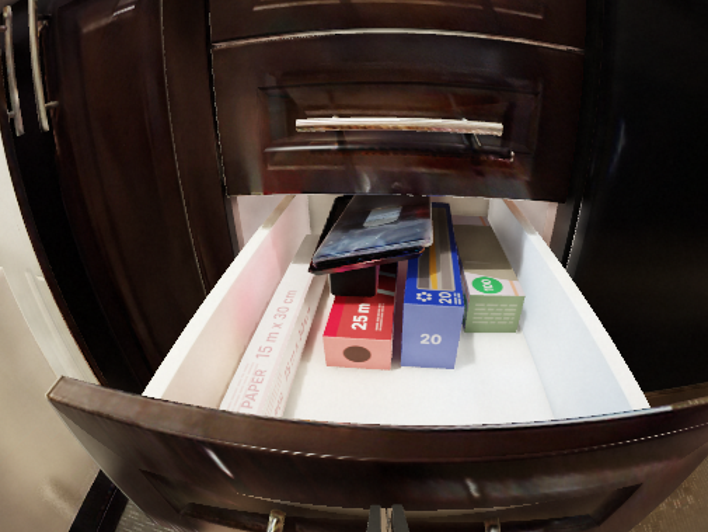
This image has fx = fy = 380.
How far is the red foil box at 345,340 located from the blue box at 443,292, in millimeters?
104 millimeters.

What's the distance from my viewpoint to the red foil box at 345,340, in millimeters?
357 millimeters.

How far off is the dark flat container at 352,244 from whoever took this picture, in millimeters?
387 millimeters.

Need the closer of pixel 282,63 and pixel 516,437 to the camera.
Pixel 516,437.

Estimate the camera's range to the drawer at 391,115. Report lengths in millimeters.
357 millimeters.

In three-dimensional space, how far apart are the drawer at 391,115 and the dark flat container at 352,244, in millimeters?
139 millimeters.

Looking at this photo, what's the depth of the blue box at 443,292, in millimeters?
347 millimeters.

From where this photo was taken, how far away is pixel 642,80, in millimeters?
241 millimeters.

